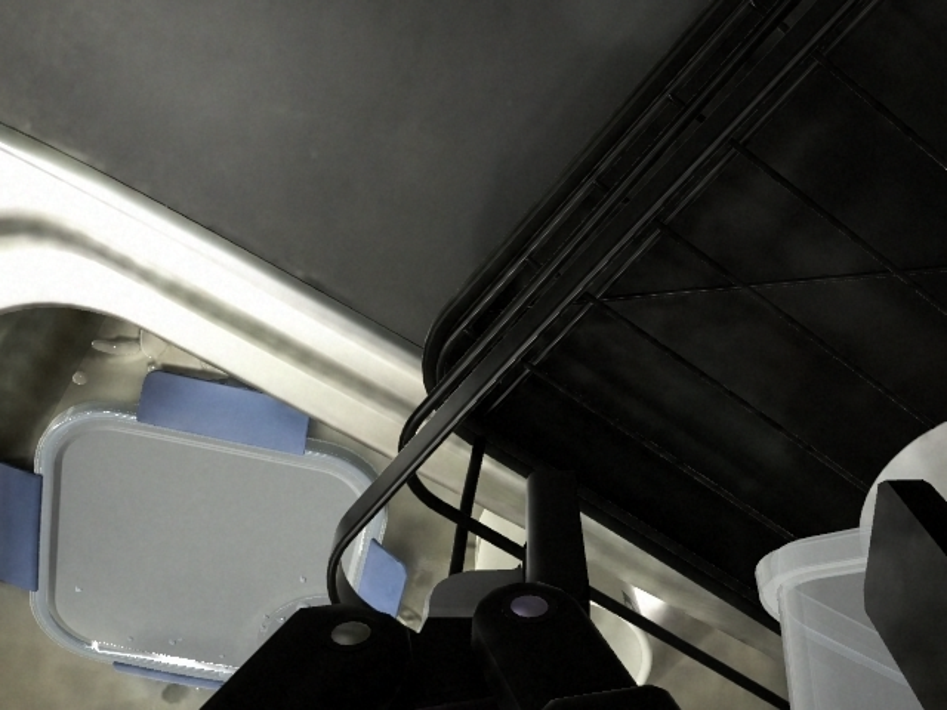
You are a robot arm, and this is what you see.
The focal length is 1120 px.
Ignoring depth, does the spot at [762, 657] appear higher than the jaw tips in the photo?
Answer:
no
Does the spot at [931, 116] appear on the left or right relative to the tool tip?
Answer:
right
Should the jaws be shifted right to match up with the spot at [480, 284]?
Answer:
no
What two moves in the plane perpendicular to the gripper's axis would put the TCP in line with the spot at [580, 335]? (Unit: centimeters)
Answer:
left 0.9; down 2.2
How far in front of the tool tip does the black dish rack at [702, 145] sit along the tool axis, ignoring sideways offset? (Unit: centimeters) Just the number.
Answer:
4.2
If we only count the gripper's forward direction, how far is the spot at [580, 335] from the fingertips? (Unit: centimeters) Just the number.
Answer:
17.6
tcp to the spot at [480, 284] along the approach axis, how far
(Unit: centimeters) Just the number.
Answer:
13.2
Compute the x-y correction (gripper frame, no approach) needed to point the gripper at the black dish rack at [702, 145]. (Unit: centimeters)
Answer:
right 0.1; up 5.1
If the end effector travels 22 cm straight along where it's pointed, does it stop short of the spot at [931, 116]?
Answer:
no
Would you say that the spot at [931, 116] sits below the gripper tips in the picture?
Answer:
no
